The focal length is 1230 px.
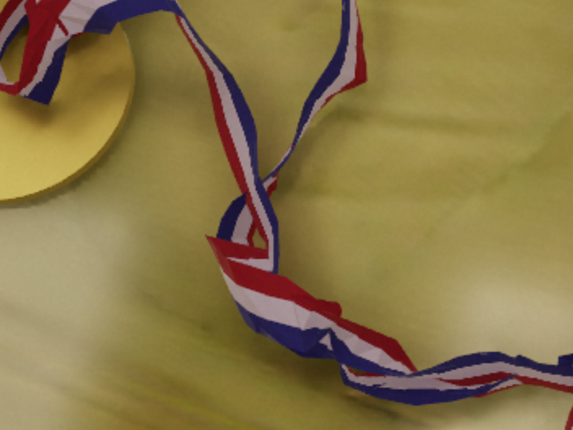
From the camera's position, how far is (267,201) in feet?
0.555

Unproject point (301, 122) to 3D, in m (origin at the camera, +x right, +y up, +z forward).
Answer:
(0.002, 0.013, 0.178)

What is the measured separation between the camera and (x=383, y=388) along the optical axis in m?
0.166

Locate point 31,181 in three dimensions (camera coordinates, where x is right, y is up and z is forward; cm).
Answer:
(-3.8, 0.5, 18.7)

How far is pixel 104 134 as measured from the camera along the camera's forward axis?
18.8 cm

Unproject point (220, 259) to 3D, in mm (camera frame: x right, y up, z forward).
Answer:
(-8, -6, 159)

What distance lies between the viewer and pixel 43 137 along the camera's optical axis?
190 millimetres

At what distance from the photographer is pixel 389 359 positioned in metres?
0.164

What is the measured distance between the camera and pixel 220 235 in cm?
17.5

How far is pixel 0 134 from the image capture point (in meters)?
0.191

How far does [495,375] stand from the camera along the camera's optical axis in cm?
16.4

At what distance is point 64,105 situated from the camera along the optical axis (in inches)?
7.54
